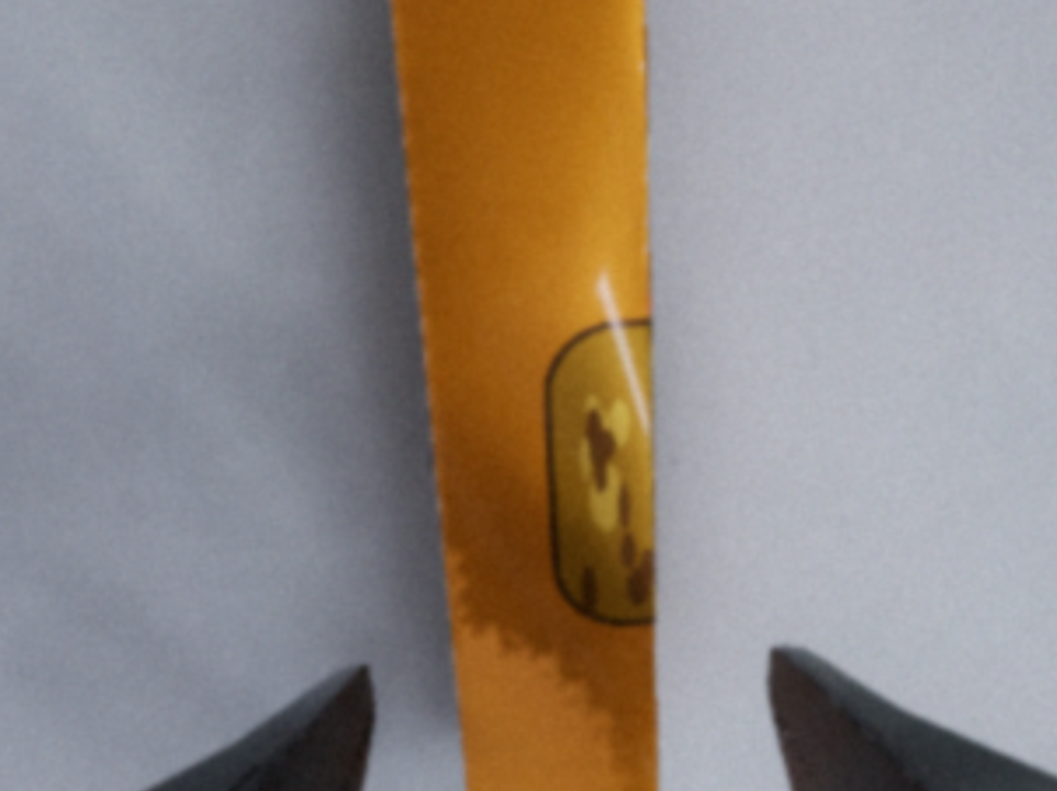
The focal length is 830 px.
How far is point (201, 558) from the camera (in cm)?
19.6
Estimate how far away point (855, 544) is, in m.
0.201
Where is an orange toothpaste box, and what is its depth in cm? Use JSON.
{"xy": [554, 320], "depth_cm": 13.9}
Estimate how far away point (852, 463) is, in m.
0.195
